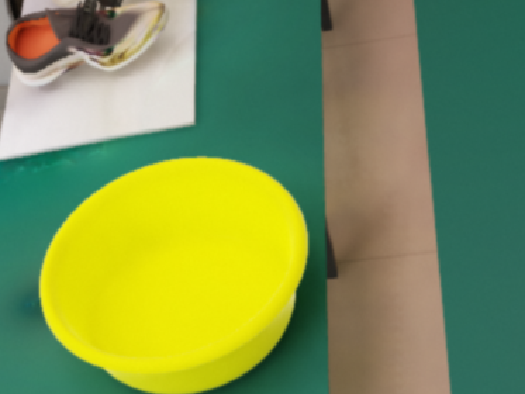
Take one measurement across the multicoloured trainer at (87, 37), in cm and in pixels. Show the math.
True size ≈ 29.8 cm
Edge pixels: (8, 55), (168, 19)
Size in pixels = √((168 - 8)² + (55 - 19)²) = 164 px
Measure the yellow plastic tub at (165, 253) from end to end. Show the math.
True size ≈ 38.0 cm
Edge pixels: (120, 381), (231, 160)
Size in pixels = √((231 - 120)² + (381 - 160)²) = 247 px
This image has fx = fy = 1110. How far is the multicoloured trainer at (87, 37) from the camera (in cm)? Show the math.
Depth = focal length · true size / size in pixels = 1110 · 29.8 / 164 = 201.7 cm
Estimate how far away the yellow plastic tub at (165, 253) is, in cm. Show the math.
Depth = focal length · true size / size in pixels = 1110 · 38.0 / 247 = 170.8 cm
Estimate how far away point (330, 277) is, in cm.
264.0
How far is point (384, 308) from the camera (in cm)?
254.9
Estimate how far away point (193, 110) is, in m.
1.990
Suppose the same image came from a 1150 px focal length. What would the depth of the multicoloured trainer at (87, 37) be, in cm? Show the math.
Depth = focal length · true size / size in pixels = 1150 · 29.8 / 164 = 209.0 cm
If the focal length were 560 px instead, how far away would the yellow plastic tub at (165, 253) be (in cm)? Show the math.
Depth = focal length · true size / size in pixels = 560 · 38.0 / 247 = 86.2 cm
